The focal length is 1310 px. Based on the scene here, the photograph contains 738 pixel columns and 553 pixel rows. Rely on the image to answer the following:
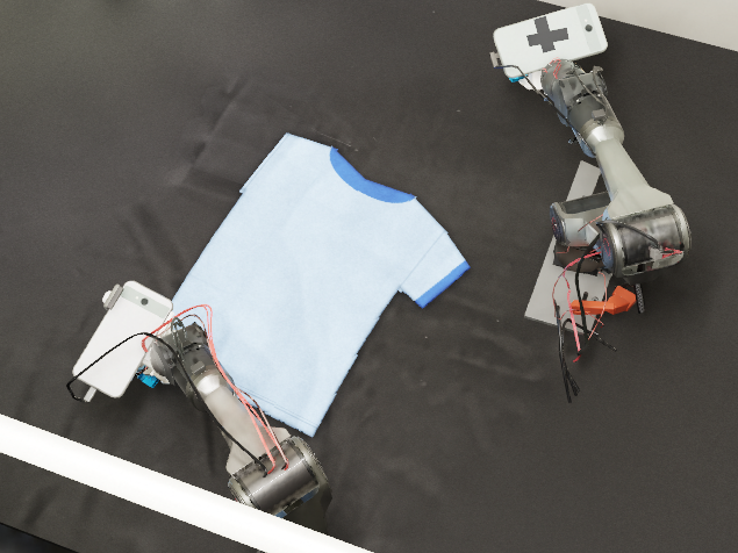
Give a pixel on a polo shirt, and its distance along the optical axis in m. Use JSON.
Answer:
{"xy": [306, 258], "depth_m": 2.012}

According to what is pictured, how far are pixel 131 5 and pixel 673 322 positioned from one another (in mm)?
1035

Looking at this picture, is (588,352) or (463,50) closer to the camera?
(588,352)

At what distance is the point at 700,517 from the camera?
184.3cm

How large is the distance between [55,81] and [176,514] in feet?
5.65

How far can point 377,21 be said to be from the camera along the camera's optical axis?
218.2 cm

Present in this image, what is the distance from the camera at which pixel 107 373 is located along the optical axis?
1.71m

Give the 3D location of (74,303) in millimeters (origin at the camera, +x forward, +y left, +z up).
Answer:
(2000, 450, -42)

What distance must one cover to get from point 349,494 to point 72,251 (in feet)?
1.91

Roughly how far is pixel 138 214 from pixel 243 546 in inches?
21.85

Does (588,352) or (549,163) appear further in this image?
(549,163)

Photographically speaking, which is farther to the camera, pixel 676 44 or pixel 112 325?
pixel 676 44

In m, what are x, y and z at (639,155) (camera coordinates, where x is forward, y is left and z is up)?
(2.069, -0.426, 0.191)

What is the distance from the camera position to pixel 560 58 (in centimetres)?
183.6

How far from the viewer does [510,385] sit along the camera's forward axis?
6.323 feet

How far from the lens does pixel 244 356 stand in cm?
195.3

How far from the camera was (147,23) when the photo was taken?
2195 millimetres

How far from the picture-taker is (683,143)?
6.806 ft
